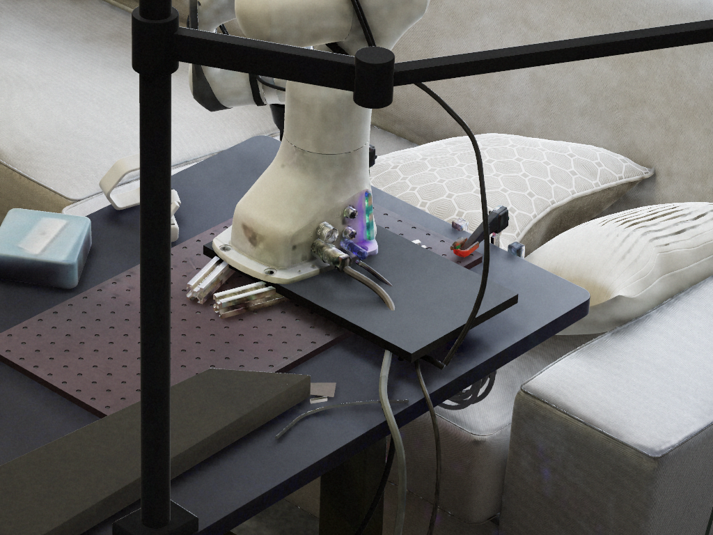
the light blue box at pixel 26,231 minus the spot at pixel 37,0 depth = -153 centimeters.
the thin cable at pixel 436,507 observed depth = 351 centimeters.
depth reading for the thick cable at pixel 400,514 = 344 centimeters.
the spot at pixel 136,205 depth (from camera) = 383 centimeters.
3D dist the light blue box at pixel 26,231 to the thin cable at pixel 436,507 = 65 centimeters.
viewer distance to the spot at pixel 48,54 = 497 centimeters.
